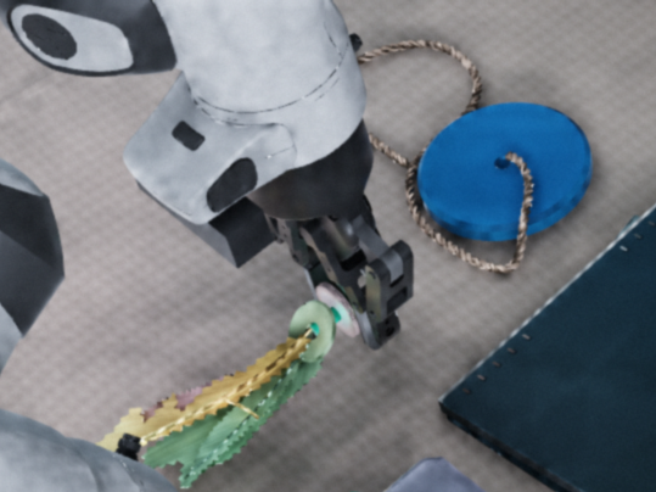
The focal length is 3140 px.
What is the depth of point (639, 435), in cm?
171.6
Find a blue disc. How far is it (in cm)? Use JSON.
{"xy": [485, 190], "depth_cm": 186.1}
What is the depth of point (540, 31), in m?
1.961
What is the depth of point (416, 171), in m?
1.903
